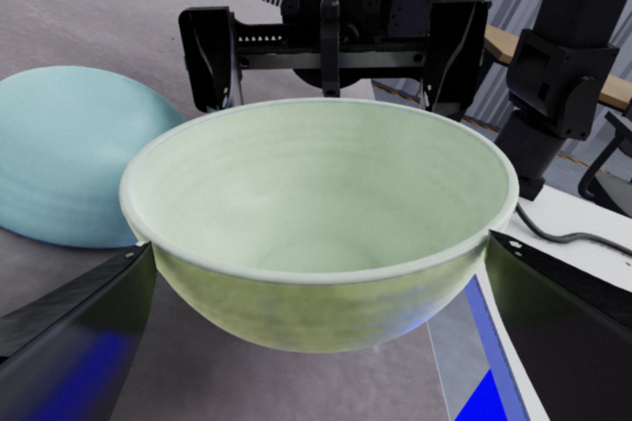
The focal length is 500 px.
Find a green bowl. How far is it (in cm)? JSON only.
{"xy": [230, 185], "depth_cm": 22.7}
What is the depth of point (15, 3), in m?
0.479
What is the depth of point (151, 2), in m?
0.637
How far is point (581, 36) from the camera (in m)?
0.423
